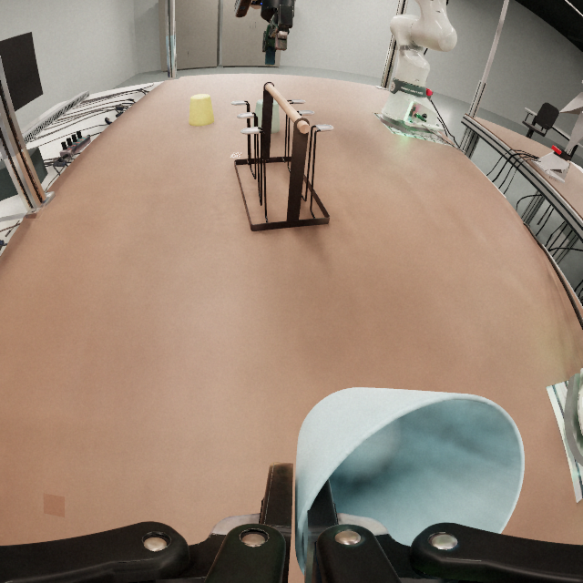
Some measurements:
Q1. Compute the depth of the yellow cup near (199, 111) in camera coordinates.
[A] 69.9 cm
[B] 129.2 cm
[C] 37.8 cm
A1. A

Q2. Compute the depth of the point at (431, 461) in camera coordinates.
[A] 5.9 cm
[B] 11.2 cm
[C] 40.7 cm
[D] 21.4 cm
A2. B

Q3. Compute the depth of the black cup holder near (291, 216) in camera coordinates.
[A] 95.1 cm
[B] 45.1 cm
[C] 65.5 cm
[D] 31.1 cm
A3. B

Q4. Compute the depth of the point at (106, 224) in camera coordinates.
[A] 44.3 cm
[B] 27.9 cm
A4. A

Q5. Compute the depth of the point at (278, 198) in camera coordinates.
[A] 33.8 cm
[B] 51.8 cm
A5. B

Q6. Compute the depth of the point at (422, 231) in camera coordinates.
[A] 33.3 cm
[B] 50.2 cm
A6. B

